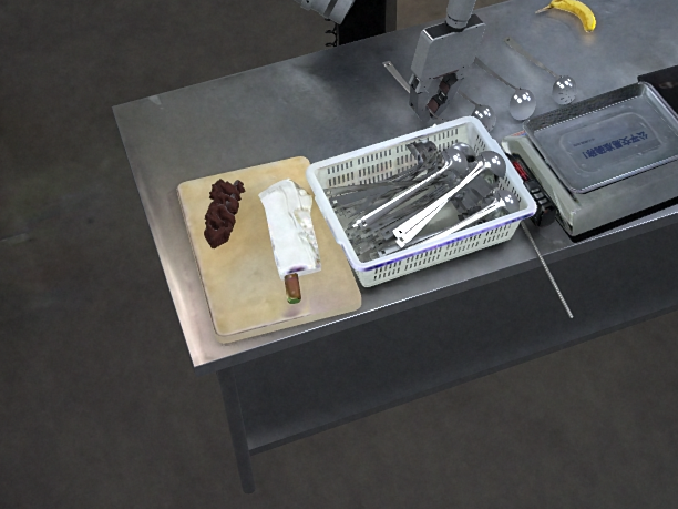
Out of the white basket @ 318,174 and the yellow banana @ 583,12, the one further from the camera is the yellow banana.
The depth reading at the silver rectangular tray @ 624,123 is 2.37 m.
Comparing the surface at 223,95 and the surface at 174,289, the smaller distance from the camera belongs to the surface at 174,289.
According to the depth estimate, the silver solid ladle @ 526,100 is 2.51 m from the camera.
